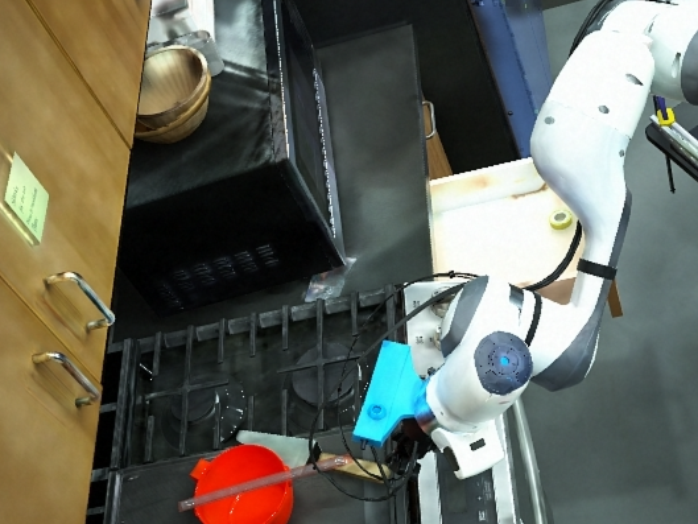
Question: Give me the depth of the translucent strip at column 201, row 500.
Options: 0.51 m | 1.64 m | 0.92 m | 0.29 m
Answer: 1.64 m

Question: Camera-wise, the stove grate at column 289, row 316 or the surface at column 498, row 392, which is closer?
Options: the surface at column 498, row 392 | the stove grate at column 289, row 316
Answer: the surface at column 498, row 392

Question: Work out how far the surface at column 148, row 416 is from the camera's viewpoint.
Options: 0.27 m | 1.00 m | 1.95 m | 0.52 m
Answer: 1.95 m

Question: Find the distance between the surface at column 230, row 198 and the camera.
Options: 0.51 m | 1.86 m | 0.98 m | 3.55 m
Answer: 1.86 m

